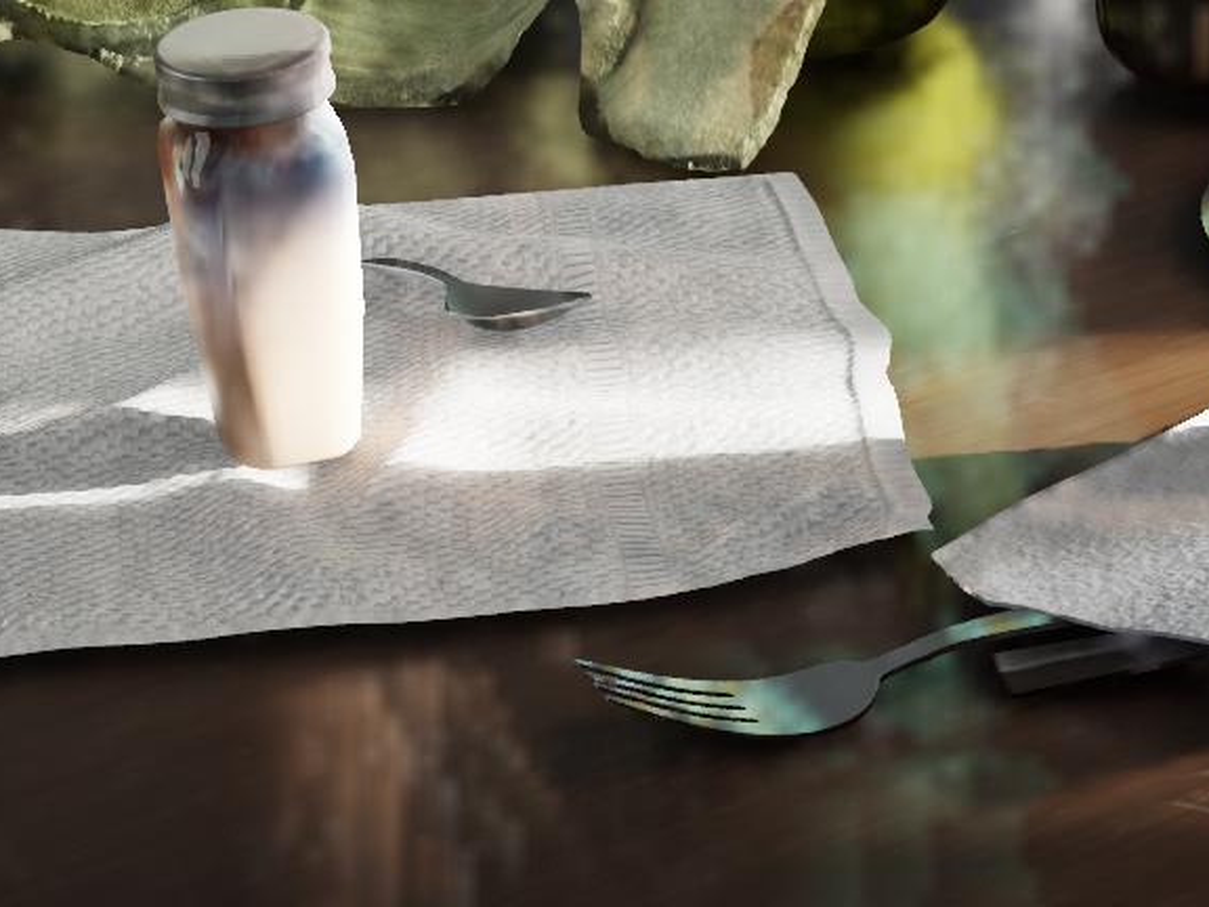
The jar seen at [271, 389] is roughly 45mm across.
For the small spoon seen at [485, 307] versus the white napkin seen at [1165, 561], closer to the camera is the white napkin.
